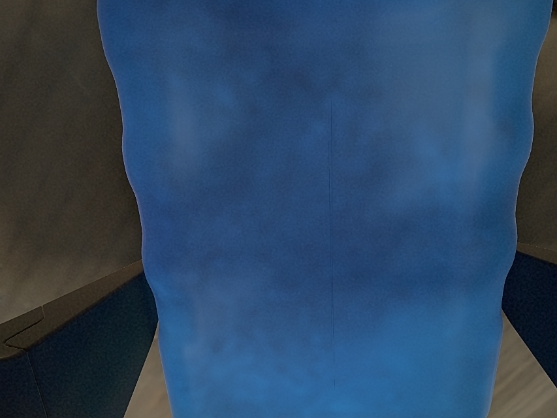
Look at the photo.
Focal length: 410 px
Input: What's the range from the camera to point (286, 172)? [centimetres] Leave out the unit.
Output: 8.3
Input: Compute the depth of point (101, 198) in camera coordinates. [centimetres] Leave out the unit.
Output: 11.2
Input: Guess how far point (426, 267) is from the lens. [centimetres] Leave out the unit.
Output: 9.0
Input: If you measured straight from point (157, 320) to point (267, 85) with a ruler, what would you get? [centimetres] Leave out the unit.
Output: 6.5
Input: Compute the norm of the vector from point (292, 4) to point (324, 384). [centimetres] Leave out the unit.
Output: 8.5
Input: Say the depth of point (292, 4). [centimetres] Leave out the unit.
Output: 7.2
